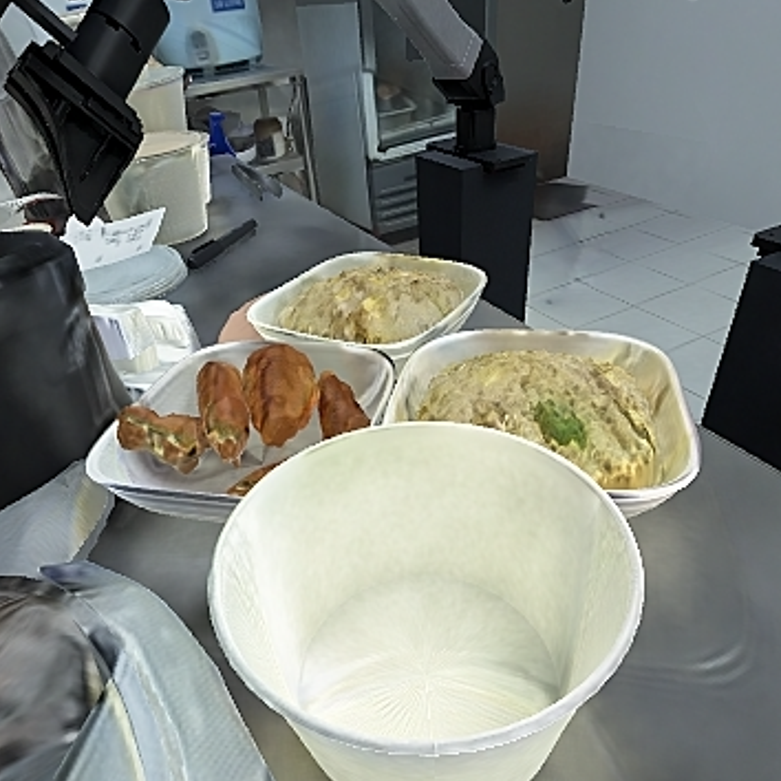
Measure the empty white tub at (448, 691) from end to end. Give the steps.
Physical size ~ 13.6 cm
Edges: (291, 457), (563, 730)
Apparent size = sqrt((563 - 291)**2 + (730 - 457)**2) = 385 px
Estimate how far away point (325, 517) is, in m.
0.26
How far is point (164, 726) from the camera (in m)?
0.15
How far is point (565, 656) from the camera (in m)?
0.23
